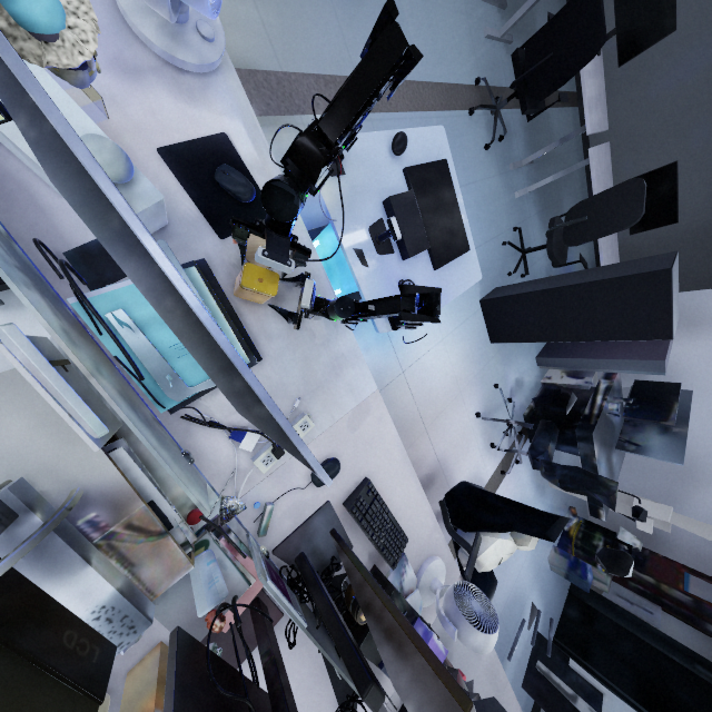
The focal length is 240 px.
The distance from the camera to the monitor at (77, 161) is 18.4 cm.
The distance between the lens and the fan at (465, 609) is 93.3 cm.
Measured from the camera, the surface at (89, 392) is 49.1 cm away.
